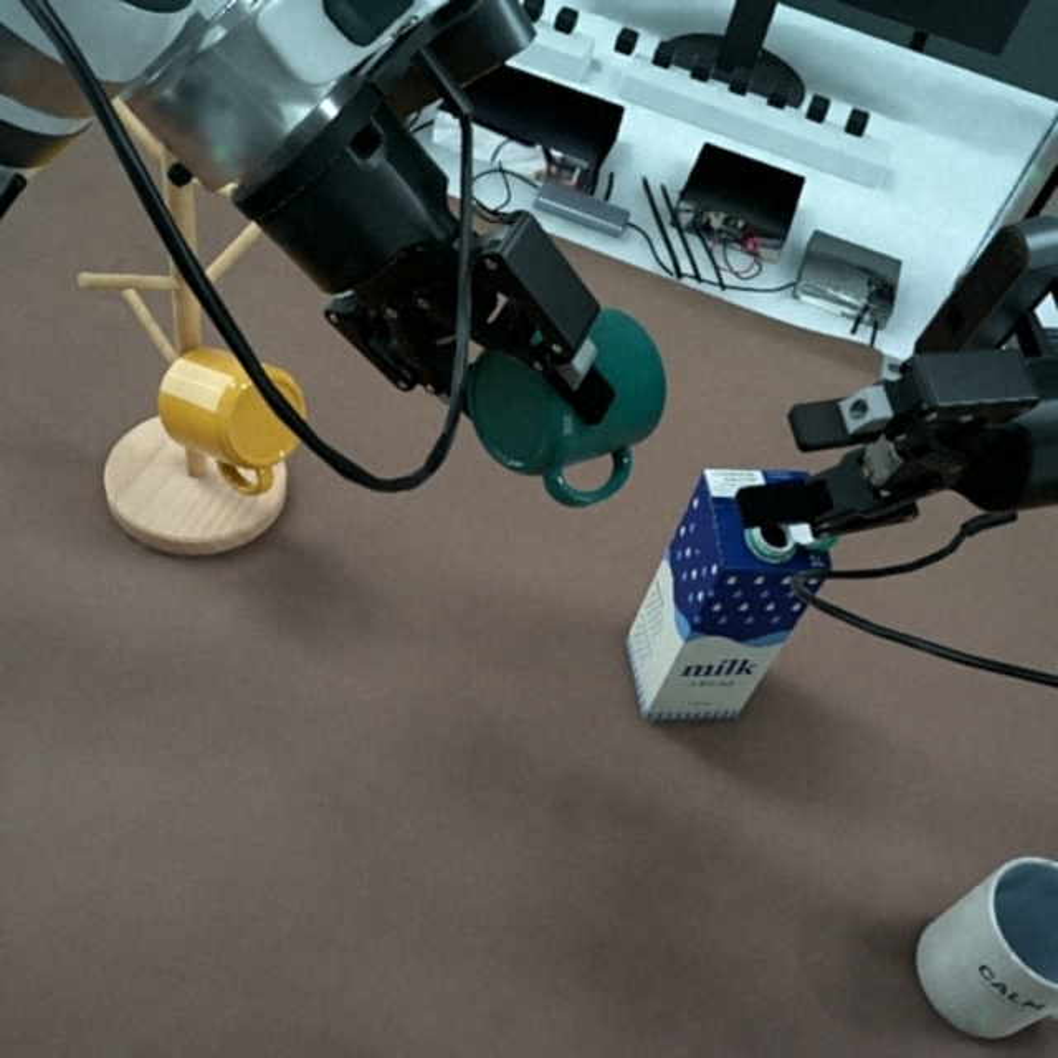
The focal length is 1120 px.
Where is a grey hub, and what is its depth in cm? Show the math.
Position in the image: (589, 212)
Opposite edges: (536, 193), (626, 226)
Span in pixels = √((626 - 536)² + (226 - 193)²) = 96 px
Physical span ≈ 10.2 cm
Distance from the camera = focal length · physical span / span in pixels = 1120 · 10.2 / 96 = 119.0 cm
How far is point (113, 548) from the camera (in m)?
0.836
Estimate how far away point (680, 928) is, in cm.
73.3
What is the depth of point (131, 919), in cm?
67.3
